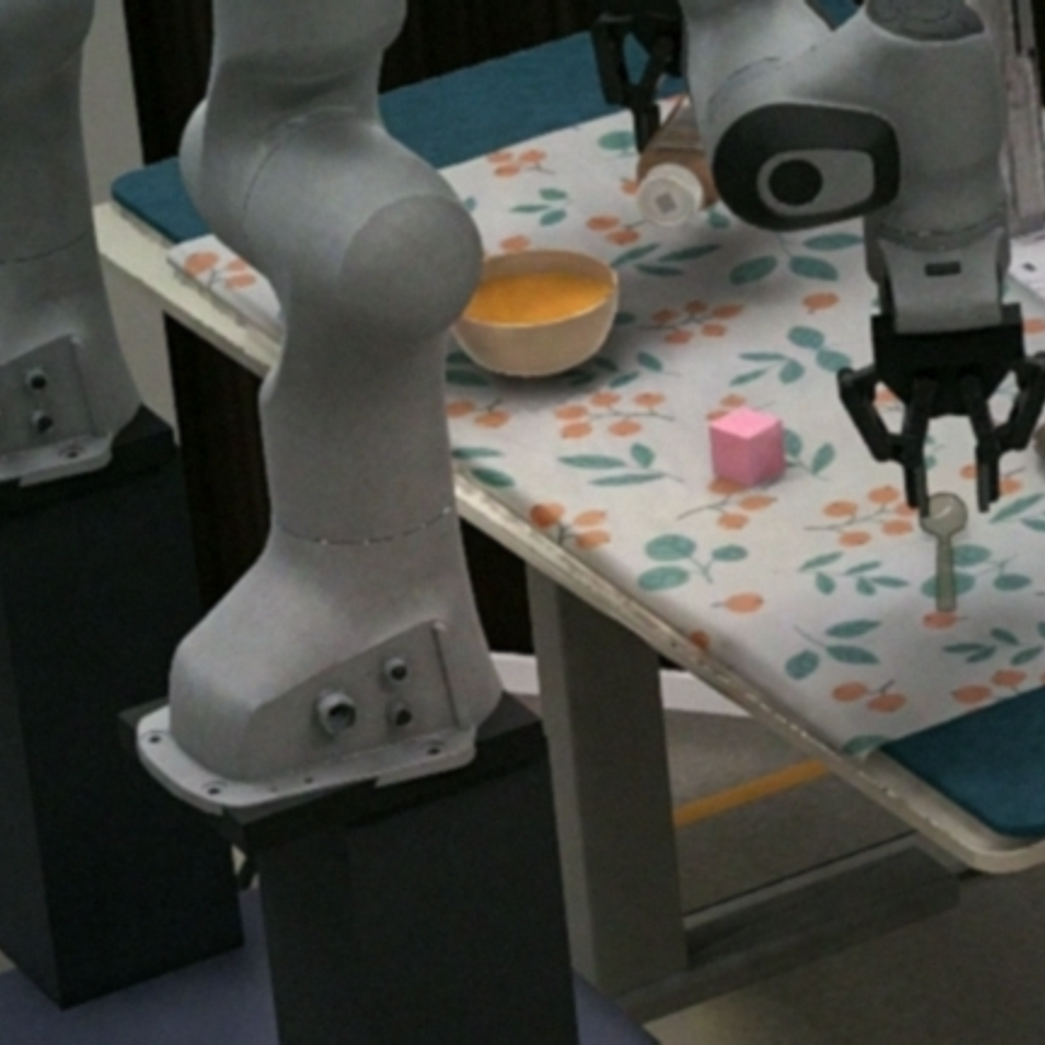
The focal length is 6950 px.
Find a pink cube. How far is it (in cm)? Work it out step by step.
Pixel: (760, 441)
Opposite edges: (743, 406), (751, 488)
Size in the image = sqrt((751 - 743)^2 + (488 - 406)^2) = 82 px
True size ≈ 5.6 cm
Depth = focal length * true size / size in the image = 6950 * 5.6 / 82 = 474.6 cm
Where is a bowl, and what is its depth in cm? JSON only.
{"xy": [552, 296], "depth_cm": 463.2}
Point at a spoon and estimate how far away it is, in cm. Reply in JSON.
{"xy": [949, 523], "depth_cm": 438.4}
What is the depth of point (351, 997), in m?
4.22
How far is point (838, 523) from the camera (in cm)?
440.0
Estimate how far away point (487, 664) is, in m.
4.19
